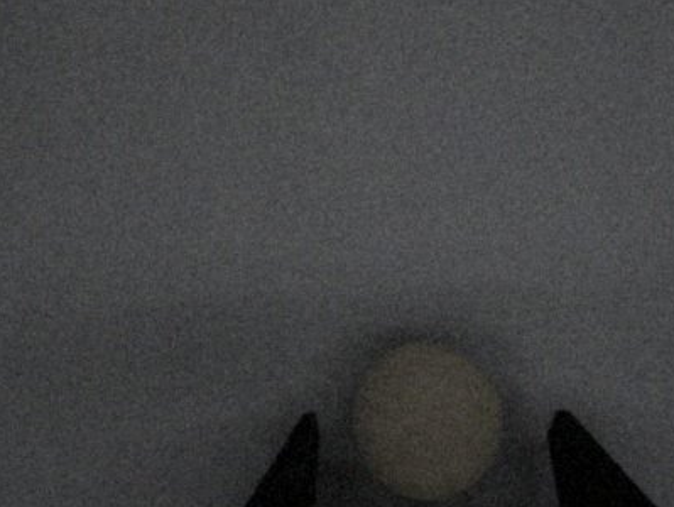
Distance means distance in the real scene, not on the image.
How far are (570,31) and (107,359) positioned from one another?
0.21 m

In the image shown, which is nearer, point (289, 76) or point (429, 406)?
point (429, 406)

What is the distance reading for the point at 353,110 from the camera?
15.6 centimetres

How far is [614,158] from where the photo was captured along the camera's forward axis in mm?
135

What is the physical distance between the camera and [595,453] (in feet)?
0.28

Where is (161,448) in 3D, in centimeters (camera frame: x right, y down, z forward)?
(-5.3, 6.2, 13.7)

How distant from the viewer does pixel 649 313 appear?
121 millimetres

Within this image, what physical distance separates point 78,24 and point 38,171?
6.3cm

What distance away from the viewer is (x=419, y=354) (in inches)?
3.97

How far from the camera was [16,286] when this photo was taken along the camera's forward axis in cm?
15.9

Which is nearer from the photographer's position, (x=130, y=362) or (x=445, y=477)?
(x=445, y=477)

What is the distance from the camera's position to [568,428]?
0.315 feet

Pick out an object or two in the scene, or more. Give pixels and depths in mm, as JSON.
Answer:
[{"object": "ball", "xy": [407, 438], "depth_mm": 89}]

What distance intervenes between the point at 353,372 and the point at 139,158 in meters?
0.11

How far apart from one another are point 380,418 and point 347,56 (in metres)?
0.13

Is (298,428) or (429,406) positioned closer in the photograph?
(429,406)

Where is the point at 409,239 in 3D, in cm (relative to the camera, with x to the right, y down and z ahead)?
(2.7, -0.5, 14.1)

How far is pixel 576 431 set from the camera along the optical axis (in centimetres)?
9.4
